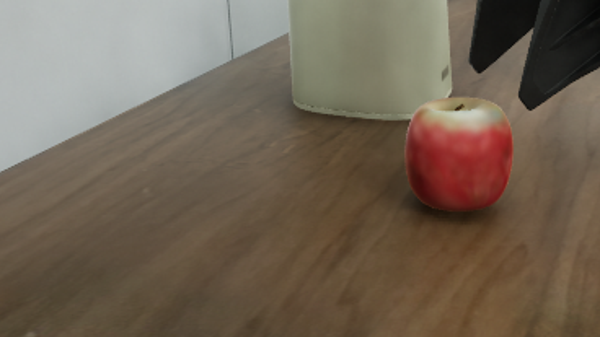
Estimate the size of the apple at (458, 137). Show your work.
True size ~ 7.2 cm
Edges: (458, 98), (458, 211)
Size in the image = 211 - 98 = 113 px
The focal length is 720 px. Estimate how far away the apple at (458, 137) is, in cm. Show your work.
Depth = focal length * true size / size in the image = 720 * 7.2 / 113 = 45.9 cm
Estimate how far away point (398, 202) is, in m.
0.465
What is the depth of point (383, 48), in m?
0.594
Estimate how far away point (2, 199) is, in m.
0.486
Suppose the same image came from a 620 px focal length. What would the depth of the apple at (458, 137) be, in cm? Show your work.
Depth = focal length * true size / size in the image = 620 * 7.2 / 113 = 39.5 cm
